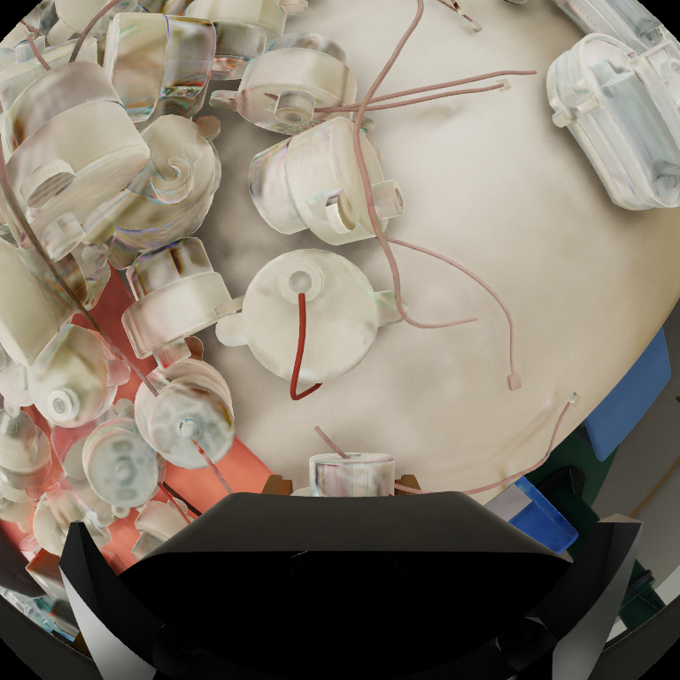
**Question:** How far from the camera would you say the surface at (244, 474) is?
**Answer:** Roughly 4.1 inches.

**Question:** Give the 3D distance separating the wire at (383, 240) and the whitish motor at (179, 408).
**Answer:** Looks like 2.5 inches.

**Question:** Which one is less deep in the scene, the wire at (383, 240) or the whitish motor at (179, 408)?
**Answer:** Going with the wire.

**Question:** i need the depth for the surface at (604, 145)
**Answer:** 2.5 inches.

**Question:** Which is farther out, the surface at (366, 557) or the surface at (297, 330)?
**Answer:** The surface at (297, 330) is the farther one.

